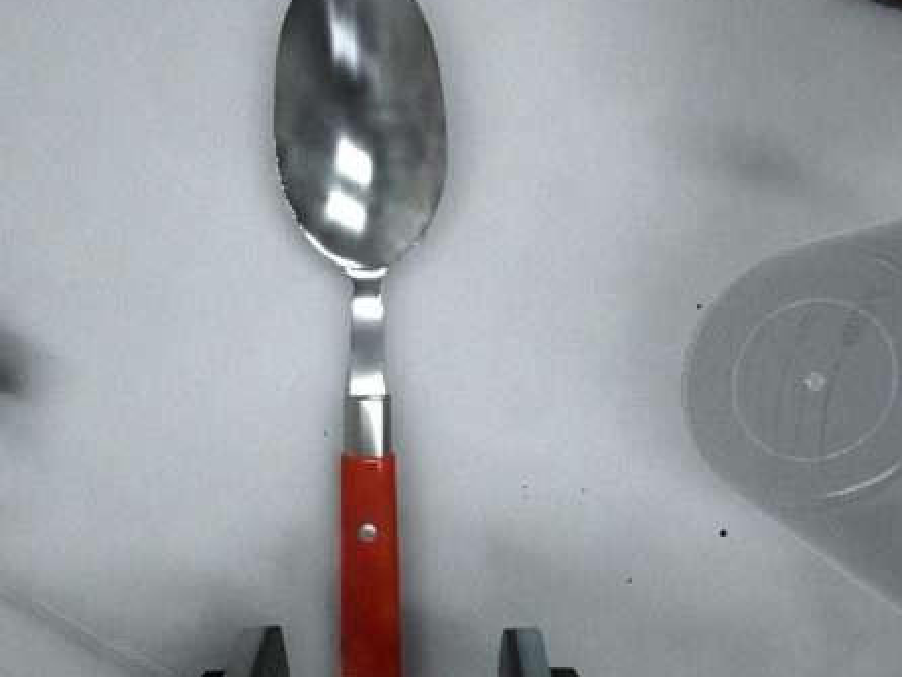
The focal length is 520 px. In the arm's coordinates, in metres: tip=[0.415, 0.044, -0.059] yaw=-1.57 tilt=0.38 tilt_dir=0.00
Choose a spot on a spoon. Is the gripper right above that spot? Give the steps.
Spoon: pixel (382, 173)
Where the gripper would land: (401, 556)
Gap right in the image: about -0.004 m
Gap up in the image: about 0.100 m
Image right, in the arm's axes = (cos(yaw), sin(yaw)) = (cos(-1.57), sin(-1.57)) = (0.001, -1.000)
Image up, in the arm's axes = (-sin(yaw), cos(yaw)) = (1.000, 0.001)
Move = gap right * image right + gap up * image up = -0.004 * (0.001, -1.000) + 0.100 * (1.000, 0.001) = (0.100, 0.004) m
Goal = tip + move = (0.415, 0.044) + (0.100, 0.004) = (0.515, 0.048) m
Distance to move = sqrt(0.100^2 + 0.004^2) = 0.100 m
Lined up (within 0.02 m)? 0.100 >= 0.02, so no
